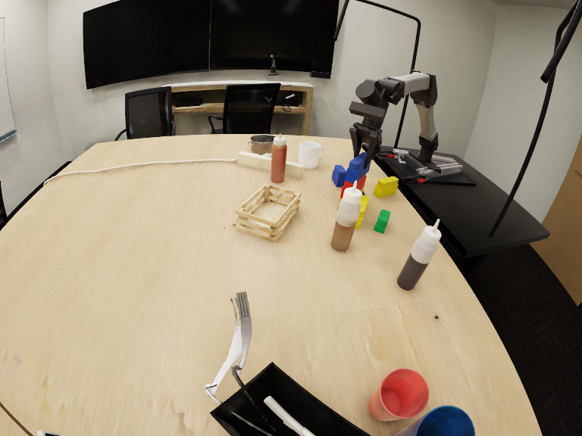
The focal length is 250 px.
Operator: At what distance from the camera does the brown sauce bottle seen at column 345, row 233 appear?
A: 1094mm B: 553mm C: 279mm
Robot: B
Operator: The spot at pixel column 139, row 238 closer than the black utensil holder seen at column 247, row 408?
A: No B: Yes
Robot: A
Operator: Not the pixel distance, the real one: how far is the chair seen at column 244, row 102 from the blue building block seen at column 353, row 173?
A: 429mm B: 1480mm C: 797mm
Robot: B
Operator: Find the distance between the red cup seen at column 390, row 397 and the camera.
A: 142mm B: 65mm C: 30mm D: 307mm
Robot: D
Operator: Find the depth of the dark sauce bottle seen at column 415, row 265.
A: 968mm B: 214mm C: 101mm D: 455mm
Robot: D
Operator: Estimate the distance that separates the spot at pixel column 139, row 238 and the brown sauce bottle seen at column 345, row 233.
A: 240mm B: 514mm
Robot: B
